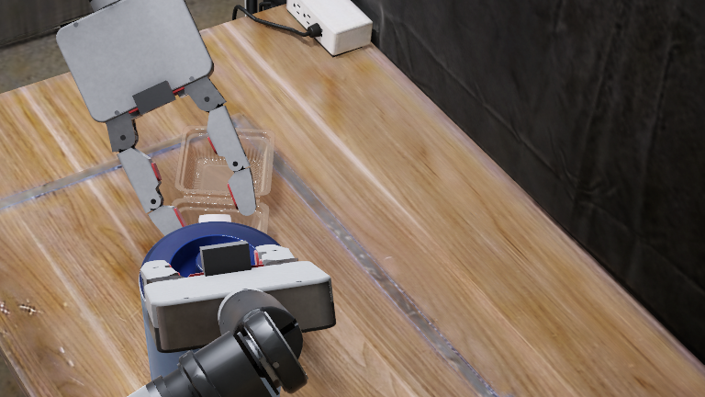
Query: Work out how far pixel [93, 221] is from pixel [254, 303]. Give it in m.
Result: 0.93 m
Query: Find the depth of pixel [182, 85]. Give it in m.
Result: 1.60 m
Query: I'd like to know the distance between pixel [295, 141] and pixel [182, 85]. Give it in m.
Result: 0.50 m
